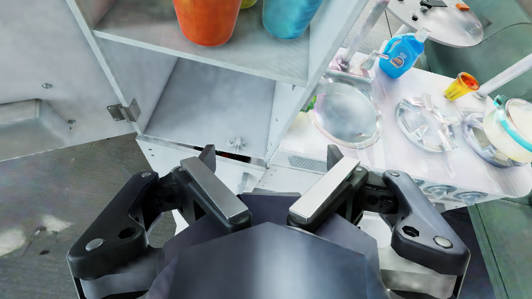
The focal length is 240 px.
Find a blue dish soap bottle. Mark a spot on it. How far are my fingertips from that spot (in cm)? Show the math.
Where the fingertips would meet: at (271, 149), depth: about 19.5 cm
Blue dish soap bottle: at (403, 54), depth: about 51.5 cm
Ahead = object depth - fingertip depth = 51.5 - 19.5 = 32.0 cm
Right of the fingertips: about 28.4 cm
Down from the fingertips: about -15.9 cm
Total distance = sqrt(ahead^2 + right^2 + down^2) = sqrt(32.0^2 + 28.4^2 + (-15.9)^2) = 45.6 cm
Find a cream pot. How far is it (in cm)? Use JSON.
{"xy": [526, 138], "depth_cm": 43.7}
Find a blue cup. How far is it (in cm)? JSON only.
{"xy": [289, 16], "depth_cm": 26.8}
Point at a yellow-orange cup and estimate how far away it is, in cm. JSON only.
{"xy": [451, 91], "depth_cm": 56.1}
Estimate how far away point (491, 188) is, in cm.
46.8
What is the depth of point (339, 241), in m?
0.09
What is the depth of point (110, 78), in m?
0.31
